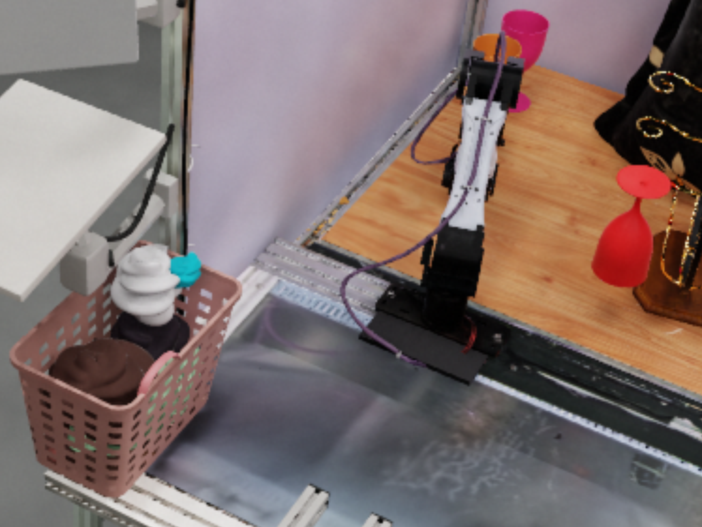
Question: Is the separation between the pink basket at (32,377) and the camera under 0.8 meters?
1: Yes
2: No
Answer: 2

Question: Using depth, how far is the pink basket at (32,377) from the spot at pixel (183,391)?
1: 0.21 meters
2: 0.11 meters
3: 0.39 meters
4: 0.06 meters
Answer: 1

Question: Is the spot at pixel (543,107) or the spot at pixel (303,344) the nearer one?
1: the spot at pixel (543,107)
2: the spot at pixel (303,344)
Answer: 2

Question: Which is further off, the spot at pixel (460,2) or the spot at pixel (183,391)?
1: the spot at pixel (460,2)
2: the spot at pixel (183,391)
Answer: 1

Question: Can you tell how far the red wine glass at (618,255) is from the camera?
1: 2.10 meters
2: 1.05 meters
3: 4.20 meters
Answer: 1

